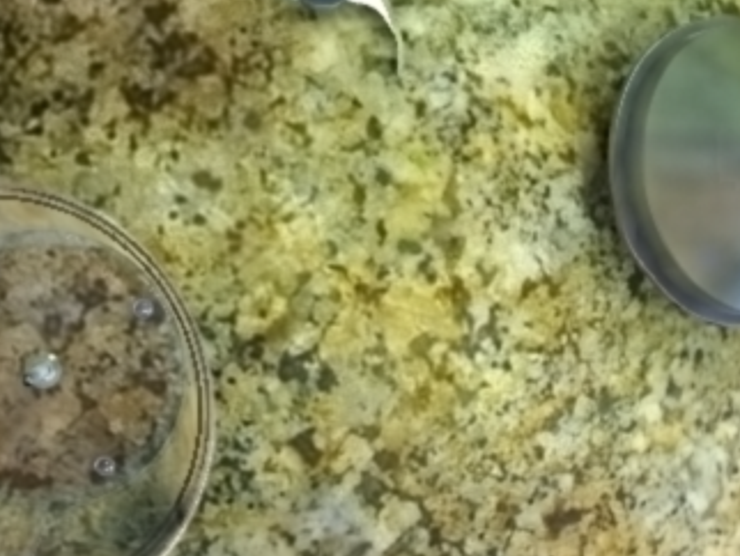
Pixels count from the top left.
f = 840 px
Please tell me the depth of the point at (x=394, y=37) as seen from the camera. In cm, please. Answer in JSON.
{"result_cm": 34.9}
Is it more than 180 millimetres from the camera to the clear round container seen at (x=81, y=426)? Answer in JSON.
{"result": true}
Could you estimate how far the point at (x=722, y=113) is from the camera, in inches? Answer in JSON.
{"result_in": 12.3}
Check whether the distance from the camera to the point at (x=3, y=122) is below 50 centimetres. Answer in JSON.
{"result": true}
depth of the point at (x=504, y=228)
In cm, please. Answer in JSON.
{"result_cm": 36.1}
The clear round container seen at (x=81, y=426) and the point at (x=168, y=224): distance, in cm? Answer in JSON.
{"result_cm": 9.0}
